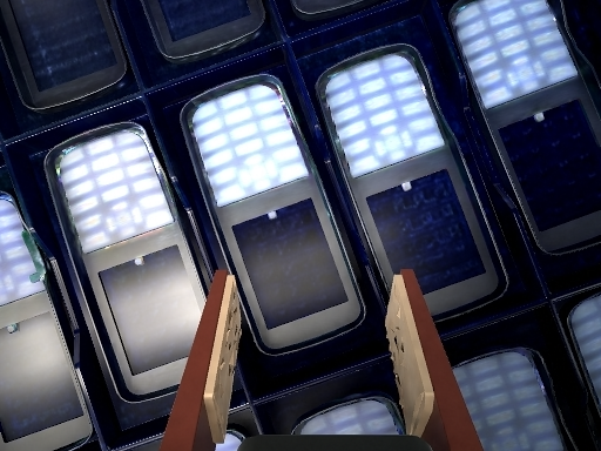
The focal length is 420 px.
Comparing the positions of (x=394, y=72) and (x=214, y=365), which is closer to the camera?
(x=214, y=365)

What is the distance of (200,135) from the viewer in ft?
0.627

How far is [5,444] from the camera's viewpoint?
0.190 metres

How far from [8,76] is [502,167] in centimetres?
22.8

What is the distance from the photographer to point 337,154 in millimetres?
184

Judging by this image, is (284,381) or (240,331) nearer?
(240,331)

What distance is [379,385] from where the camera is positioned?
18.8 cm

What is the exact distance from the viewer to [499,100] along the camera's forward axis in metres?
0.187

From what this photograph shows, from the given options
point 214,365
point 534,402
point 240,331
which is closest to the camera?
point 214,365

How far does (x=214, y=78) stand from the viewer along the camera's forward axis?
0.612ft

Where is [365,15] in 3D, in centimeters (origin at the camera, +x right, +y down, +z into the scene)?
(2.8, -9.0, 18.1)

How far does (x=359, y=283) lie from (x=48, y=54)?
179mm

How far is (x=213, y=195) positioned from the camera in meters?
0.191

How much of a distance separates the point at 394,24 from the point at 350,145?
0.198 feet

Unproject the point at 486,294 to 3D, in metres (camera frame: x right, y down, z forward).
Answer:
(0.082, 0.030, 0.185)

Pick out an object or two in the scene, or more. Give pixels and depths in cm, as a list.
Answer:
- handset [92,83]: 19.3 cm

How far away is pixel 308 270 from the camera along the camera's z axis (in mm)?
191

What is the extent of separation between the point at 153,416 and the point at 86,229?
0.295ft
